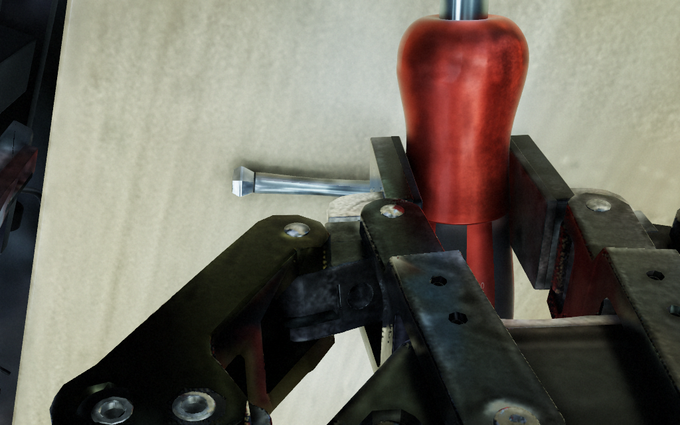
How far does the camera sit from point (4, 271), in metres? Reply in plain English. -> Point (4, 271) lies at roughly 1.173 m from the camera.
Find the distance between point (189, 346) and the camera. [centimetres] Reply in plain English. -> Looking through the camera, point (189, 346) is about 9.3 cm away.
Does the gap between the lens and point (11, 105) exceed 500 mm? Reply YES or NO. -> YES
